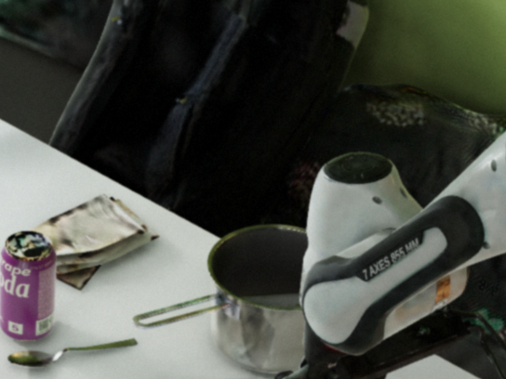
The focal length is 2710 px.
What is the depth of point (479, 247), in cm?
249.8
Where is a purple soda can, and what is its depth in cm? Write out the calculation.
Location: (22, 305)
Opposite edges: (25, 340), (29, 231)
Apparent size = √((29 - 25)² + (340 - 231)²) = 109 px
True size ≈ 13.0 cm
Depth = focal length · true size / apparent size = 2710 · 13.0 / 109 = 323.2 cm
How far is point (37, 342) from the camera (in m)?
3.216
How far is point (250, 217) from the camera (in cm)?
371.3
